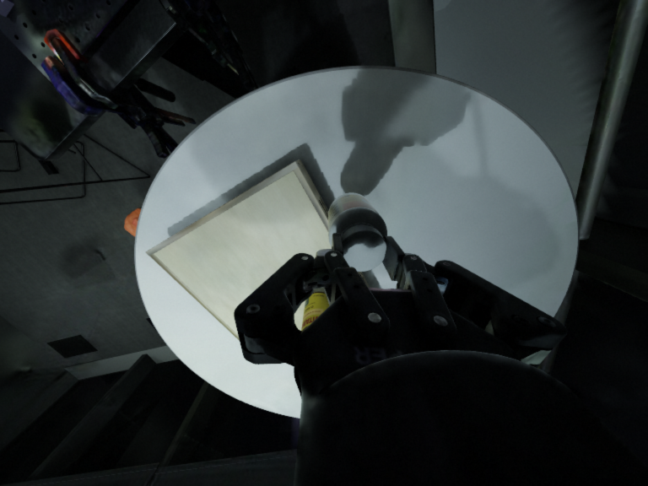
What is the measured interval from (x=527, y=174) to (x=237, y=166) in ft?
1.499

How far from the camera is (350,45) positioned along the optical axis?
3.486ft

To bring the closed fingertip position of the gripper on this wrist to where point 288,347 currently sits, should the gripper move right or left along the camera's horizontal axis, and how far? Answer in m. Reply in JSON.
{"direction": "left", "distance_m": 0.046}

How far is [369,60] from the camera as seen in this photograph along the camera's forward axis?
1.086 metres

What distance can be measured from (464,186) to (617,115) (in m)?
0.419

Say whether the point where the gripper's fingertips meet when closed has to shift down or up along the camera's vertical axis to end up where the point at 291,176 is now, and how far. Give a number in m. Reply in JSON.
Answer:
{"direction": "up", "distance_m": 0.090}

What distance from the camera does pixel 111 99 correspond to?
12.47 inches

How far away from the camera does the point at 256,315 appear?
0.079 m

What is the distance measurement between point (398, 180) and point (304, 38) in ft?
4.160

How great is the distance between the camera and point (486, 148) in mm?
292

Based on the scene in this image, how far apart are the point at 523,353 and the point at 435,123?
30.4 cm

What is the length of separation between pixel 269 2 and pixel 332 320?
158.5cm

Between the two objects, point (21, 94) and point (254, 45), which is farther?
point (254, 45)

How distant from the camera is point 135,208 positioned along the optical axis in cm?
144.8

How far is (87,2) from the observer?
0.278 m

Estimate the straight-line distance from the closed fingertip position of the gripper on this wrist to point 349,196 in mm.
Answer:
74

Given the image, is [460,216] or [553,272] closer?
[460,216]

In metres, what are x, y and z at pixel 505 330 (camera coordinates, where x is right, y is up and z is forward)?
(0.077, -0.037, 0.083)

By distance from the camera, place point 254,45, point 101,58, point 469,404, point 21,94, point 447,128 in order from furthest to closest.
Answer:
1. point 254,45
2. point 21,94
3. point 101,58
4. point 447,128
5. point 469,404

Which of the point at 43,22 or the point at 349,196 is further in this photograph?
the point at 43,22

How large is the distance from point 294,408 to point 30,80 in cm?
94.2

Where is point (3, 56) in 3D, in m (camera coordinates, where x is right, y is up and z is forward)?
(-0.515, 0.299, 0.314)

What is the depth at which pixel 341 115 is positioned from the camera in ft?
0.903

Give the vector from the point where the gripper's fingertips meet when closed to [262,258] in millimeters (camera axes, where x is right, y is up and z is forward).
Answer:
(-132, -24, 143)

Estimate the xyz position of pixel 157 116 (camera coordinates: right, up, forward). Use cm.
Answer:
(-34.4, 26.2, 40.3)

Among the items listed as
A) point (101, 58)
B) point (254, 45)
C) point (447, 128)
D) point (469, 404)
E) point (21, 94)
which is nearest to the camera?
point (469, 404)

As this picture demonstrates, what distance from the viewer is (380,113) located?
0.274m
